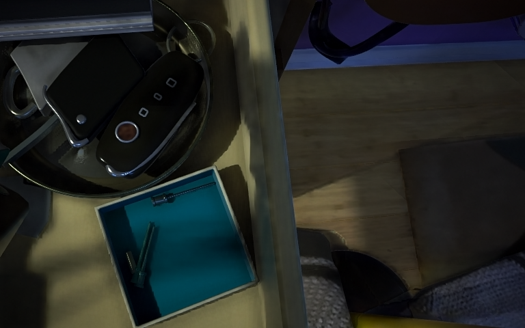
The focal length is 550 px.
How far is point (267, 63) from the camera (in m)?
0.274
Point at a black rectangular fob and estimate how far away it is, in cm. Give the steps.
Position in the image: (74, 101)
Edge pixels: (43, 85), (99, 133)
Apparent size = sqrt((99 - 43)^2 + (133 - 85)^2) = 74 px
Real size: about 4.0 cm
Depth = focal length * real size / apparent size = 550 * 4.0 / 74 = 29.7 cm
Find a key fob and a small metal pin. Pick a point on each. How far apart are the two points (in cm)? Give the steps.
Key fob: at (149, 137), depth: about 30.8 cm
Small metal pin: at (155, 199), depth: about 31.5 cm
Offset across the image: about 3.6 cm
Depth offset = 31.5 - 30.8 = 0.7 cm
Straight-line distance = sqrt(offset across the image^2 + depth offset^2) = sqrt(3.6^2 + 0.7^2) = 3.7 cm
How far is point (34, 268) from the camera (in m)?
0.303
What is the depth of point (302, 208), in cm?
134.6
